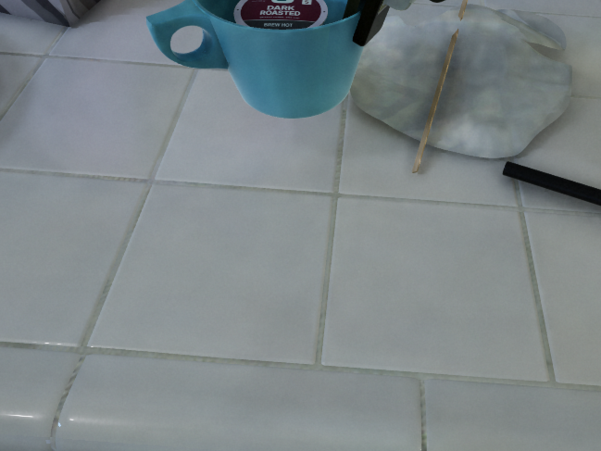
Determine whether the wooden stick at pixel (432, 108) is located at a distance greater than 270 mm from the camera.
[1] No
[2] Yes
2
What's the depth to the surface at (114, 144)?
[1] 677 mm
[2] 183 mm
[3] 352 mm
3
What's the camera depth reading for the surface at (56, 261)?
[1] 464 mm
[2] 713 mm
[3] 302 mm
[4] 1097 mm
3
